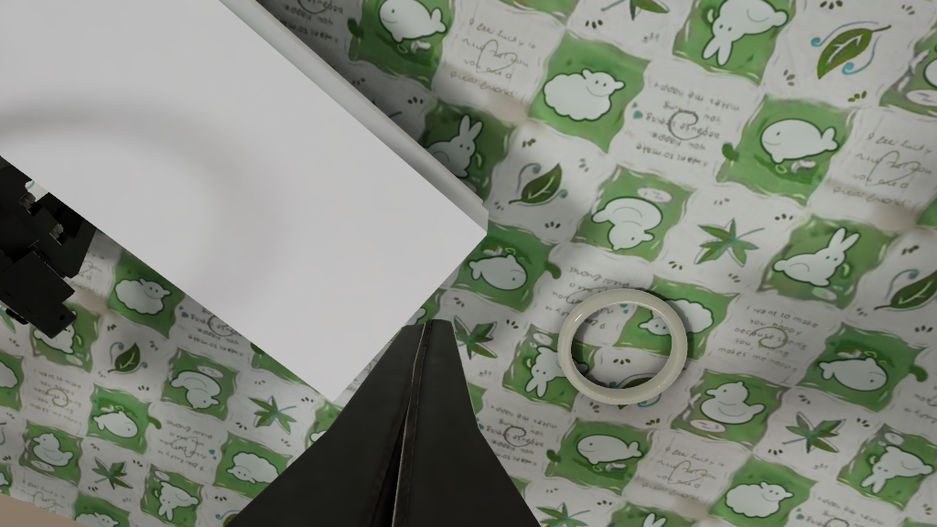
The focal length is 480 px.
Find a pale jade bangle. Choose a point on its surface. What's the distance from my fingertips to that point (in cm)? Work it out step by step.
Where the fingertips would meet: at (428, 343), depth ≈ 9.4 cm
Pale jade bangle: at (585, 385), depth ≈ 27.2 cm
Ahead = object depth - fingertip depth = 27.2 - 9.4 = 17.8 cm
Right of the fingertips ≈ 7.4 cm
Down from the fingertips ≈ 5.3 cm
Total distance = sqrt(ahead^2 + right^2 + down^2) = sqrt(17.8^2 + 7.4^2 + 5.3^2) = 20.0 cm
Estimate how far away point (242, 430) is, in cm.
32.3
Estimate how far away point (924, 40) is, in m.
0.218
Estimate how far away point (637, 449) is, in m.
0.294
